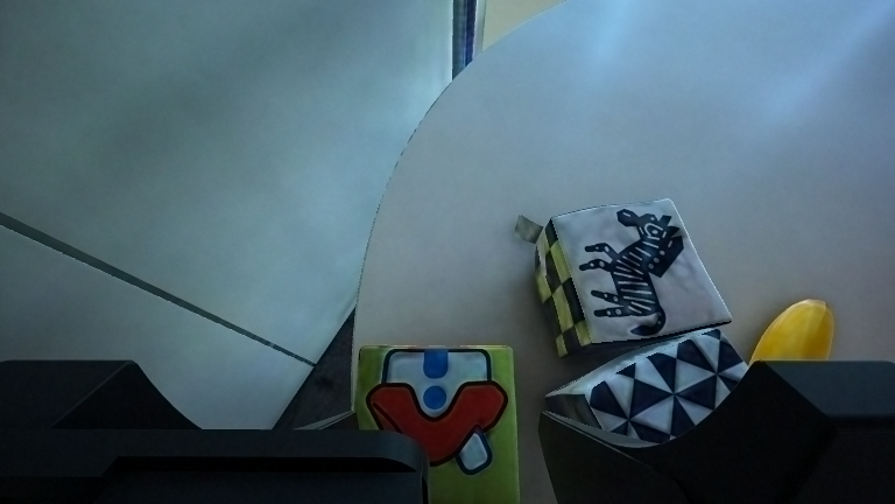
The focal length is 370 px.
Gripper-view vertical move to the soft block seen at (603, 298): up
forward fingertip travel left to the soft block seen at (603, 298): 64 mm
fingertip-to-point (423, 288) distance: 144 mm
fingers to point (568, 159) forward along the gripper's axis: 241 mm
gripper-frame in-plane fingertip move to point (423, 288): 20 mm left, 25 mm down
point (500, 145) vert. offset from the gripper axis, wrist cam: 64 mm up
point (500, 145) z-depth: 350 mm
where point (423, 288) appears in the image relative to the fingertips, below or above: above
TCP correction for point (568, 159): 109 mm right, 54 mm up
